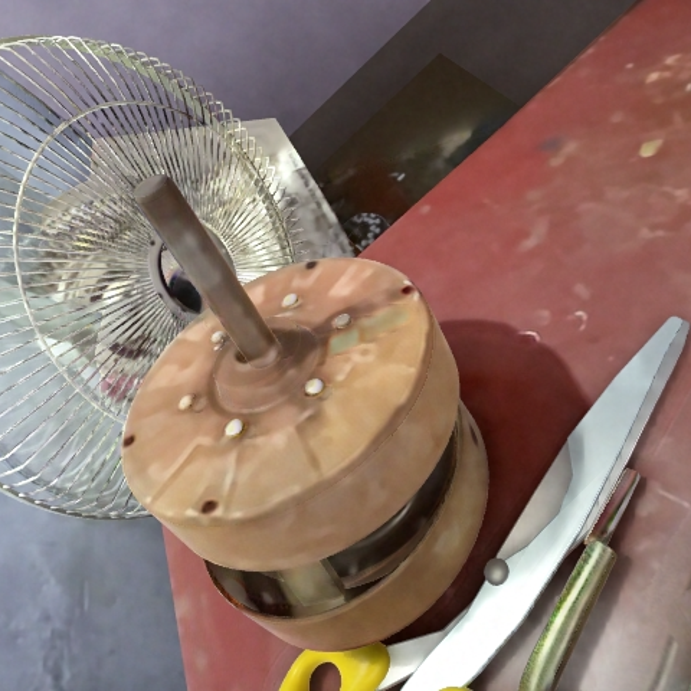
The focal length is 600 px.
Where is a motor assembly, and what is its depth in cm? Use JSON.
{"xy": [264, 475], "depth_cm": 19.6}
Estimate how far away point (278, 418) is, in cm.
21.2
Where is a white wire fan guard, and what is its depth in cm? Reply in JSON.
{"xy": [94, 46], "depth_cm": 58.1}
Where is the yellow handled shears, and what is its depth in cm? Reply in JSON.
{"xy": [593, 446], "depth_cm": 24.6}
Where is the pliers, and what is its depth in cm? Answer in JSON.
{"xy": [559, 624], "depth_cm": 21.5}
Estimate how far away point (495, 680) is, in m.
0.233
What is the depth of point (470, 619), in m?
0.239
